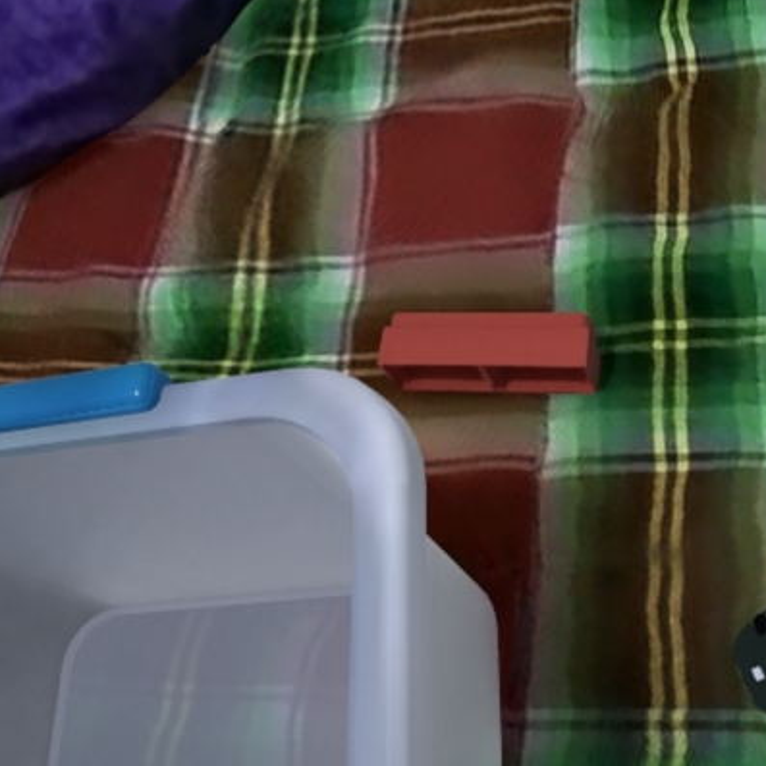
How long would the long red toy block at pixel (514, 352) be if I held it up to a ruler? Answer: Approx. 3 inches.
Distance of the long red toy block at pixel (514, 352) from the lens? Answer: Approx. 12 inches.
